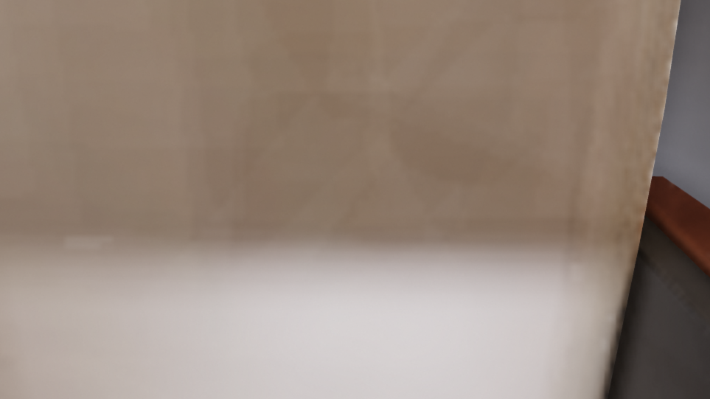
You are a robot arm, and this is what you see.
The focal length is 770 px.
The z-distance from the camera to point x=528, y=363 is 2.0 inches.
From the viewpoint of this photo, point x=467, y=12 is 1.6 inches away.
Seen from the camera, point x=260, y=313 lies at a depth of 1.9 inches.
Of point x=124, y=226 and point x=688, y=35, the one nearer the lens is point x=124, y=226.
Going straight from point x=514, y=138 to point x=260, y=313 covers 0.7 inches.
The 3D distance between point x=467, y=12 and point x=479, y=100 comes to 0.2 inches.
